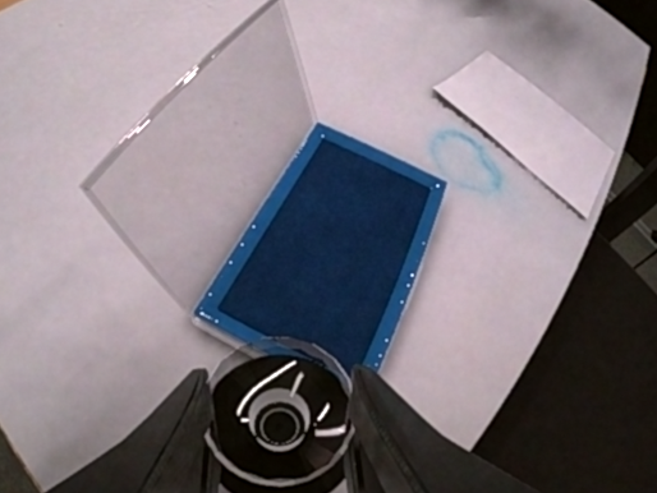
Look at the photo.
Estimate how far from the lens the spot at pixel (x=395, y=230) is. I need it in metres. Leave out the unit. 0.221
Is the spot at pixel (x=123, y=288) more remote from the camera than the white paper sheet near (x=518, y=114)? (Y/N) N
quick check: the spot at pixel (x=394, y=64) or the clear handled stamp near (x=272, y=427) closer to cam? clear handled stamp near (x=272, y=427)
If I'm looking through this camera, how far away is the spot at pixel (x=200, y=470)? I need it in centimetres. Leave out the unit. 7.9
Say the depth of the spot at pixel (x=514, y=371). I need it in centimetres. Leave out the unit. 21.0
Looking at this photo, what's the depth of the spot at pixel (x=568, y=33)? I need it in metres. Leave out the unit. 0.413
